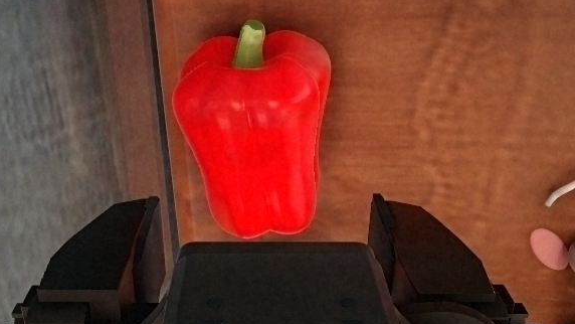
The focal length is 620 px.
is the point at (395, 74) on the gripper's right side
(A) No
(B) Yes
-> B
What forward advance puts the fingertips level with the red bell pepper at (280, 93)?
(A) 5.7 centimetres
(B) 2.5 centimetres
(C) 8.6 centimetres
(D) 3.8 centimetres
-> B
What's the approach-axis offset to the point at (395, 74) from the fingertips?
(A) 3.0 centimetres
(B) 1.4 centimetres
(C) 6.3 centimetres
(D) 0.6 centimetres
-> C
